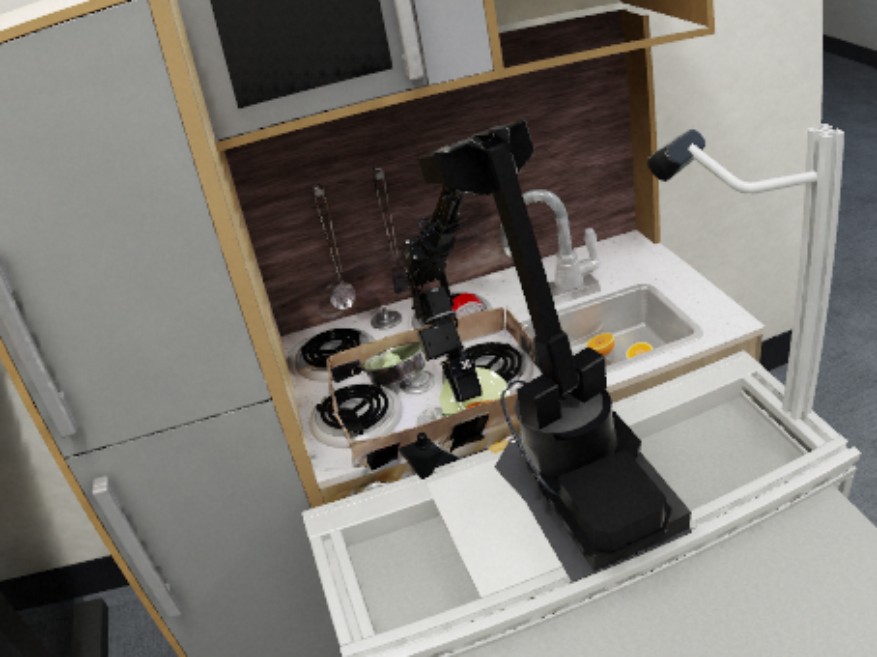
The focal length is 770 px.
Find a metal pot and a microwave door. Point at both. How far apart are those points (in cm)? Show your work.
Metal pot: at (414, 360), depth ~ 105.6 cm
Microwave door: at (284, 20), depth ~ 80.9 cm
Gap in the image plane ~ 42.2 cm
Depth gap = 105.6 - 80.9 = 24.7 cm
Distance = sqrt(gap in the image plane**2 + depth gap**2) = sqrt(42.2**2 + 24.7**2) = 48.9 cm
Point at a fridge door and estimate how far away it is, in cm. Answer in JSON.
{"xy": [161, 505], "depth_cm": 90.4}
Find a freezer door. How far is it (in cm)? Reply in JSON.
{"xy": [141, 283], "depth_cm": 77.0}
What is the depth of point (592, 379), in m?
0.80
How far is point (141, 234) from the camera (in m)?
0.75
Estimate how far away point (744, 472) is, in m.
0.84
